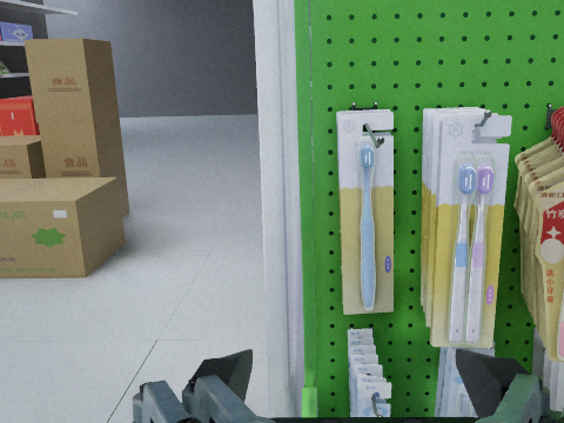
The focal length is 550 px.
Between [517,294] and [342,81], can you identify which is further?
[517,294]

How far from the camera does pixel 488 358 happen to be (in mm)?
183

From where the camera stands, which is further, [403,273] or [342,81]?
[403,273]

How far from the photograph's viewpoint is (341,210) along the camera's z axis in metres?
0.64

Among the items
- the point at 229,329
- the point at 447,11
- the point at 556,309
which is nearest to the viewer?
the point at 556,309

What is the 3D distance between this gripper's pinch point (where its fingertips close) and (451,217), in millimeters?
337

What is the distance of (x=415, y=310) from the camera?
2.289 ft

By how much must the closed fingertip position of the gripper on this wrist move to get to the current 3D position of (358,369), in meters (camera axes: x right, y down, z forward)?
(0.058, 0.122, 0.398)

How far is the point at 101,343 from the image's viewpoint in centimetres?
179.2

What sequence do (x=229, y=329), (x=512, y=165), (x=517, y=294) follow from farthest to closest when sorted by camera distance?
(x=229, y=329), (x=517, y=294), (x=512, y=165)

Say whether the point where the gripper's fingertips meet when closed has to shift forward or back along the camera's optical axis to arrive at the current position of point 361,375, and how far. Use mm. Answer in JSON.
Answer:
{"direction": "forward", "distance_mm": 377}

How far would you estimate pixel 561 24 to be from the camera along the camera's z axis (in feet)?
1.95

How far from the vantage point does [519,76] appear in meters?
0.61

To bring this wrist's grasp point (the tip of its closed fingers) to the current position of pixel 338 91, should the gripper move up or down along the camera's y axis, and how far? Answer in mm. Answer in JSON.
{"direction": "up", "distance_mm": 196}

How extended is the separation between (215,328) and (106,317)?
1.350 ft

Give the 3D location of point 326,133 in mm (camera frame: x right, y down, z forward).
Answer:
(52, -92, 646)

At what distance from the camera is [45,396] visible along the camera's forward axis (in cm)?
151.9

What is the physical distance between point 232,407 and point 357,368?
0.52 m

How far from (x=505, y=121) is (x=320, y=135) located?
0.720 feet

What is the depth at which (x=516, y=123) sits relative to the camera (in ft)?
2.06

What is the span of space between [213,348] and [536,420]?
1.65 meters

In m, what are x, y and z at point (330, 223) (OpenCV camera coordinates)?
(0.060, 0.015, 0.675)

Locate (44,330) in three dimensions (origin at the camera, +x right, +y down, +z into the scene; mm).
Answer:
(-795, 399, 1900)

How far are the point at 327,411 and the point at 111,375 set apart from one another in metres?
1.04

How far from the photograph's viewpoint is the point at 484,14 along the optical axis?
598 millimetres

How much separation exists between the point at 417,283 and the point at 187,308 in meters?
1.45
